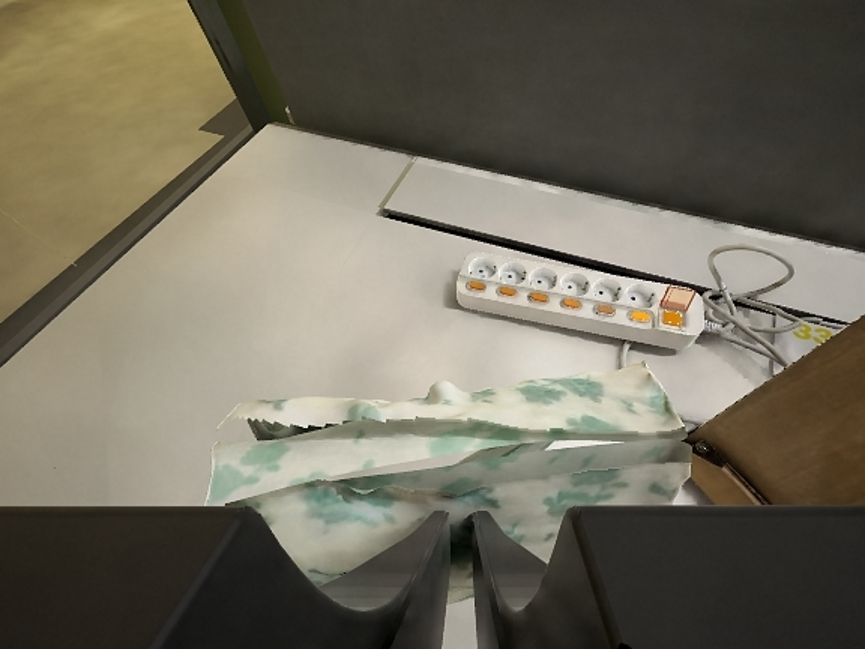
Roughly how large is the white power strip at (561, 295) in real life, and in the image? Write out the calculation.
Actual size ≈ 34.0 cm
Endpoints: (458, 275), (720, 326)
Size in pixels = √((720 − 458)² + (326 − 275)²) = 267 px
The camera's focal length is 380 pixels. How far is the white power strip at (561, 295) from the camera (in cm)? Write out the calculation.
Distance from the camera = focal length × actual size ÷ size in pixels = 380 × 34.0 ÷ 267 = 48.4 cm
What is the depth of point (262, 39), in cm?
65.1
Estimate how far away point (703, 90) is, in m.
0.50
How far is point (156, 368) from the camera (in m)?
0.49
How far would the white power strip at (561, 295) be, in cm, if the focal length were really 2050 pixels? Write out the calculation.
Distance from the camera = focal length × actual size ÷ size in pixels = 2050 × 34.0 ÷ 267 = 261.0 cm
